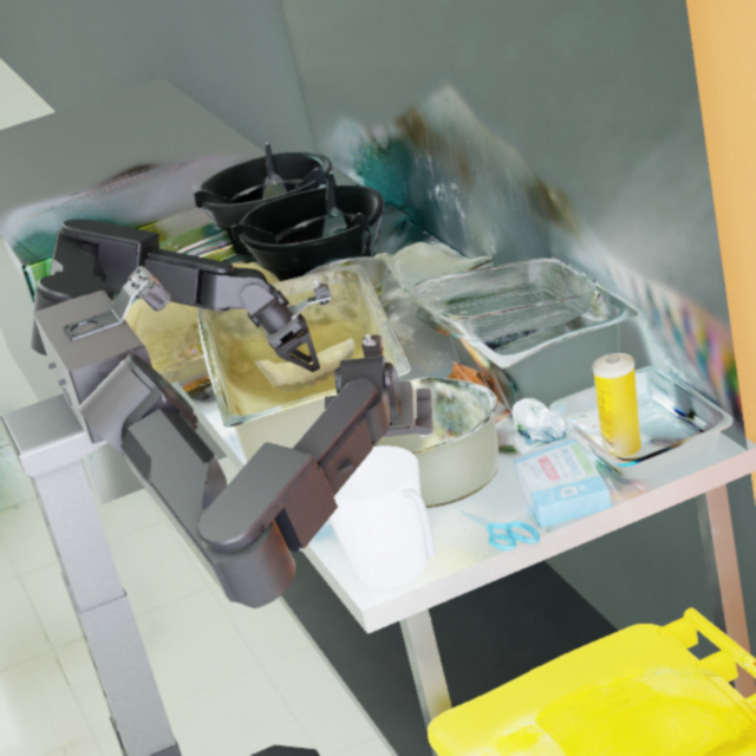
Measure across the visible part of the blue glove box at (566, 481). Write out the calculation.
True span: about 11.2 cm
Opposite edges: (526, 496), (596, 470)
Apparent span = sqrt((596 - 526)^2 + (496 - 470)^2) = 75 px
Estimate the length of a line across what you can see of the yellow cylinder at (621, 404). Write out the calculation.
True span: about 6.2 cm
Opposite edges: (597, 407), (637, 403)
Apparent span = sqrt((637 - 597)^2 + (407 - 403)^2) = 40 px
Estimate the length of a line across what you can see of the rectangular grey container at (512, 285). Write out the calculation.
True span: about 30.8 cm
Opposite edges: (417, 316), (595, 283)
Apparent span = sqrt((595 - 417)^2 + (316 - 283)^2) = 181 px
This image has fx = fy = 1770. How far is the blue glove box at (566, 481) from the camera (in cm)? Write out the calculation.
Distance from the camera = focal length * true span / apparent span = 1770 * 11.2 / 75 = 264.3 cm
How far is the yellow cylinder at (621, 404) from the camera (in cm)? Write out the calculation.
Distance from the camera = focal length * true span / apparent span = 1770 * 6.2 / 40 = 274.4 cm
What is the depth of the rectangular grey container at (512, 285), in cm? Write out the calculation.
Distance from the camera = focal length * true span / apparent span = 1770 * 30.8 / 181 = 301.2 cm
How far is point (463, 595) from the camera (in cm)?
365.8
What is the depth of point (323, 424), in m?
2.208
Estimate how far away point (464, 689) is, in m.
3.377
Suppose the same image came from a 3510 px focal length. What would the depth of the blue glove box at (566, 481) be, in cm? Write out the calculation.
Distance from the camera = focal length * true span / apparent span = 3510 * 11.2 / 75 = 524.2 cm
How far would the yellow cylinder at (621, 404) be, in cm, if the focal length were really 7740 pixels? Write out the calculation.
Distance from the camera = focal length * true span / apparent span = 7740 * 6.2 / 40 = 1199.7 cm
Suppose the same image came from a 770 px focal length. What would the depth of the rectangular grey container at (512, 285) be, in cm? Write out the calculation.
Distance from the camera = focal length * true span / apparent span = 770 * 30.8 / 181 = 131.0 cm
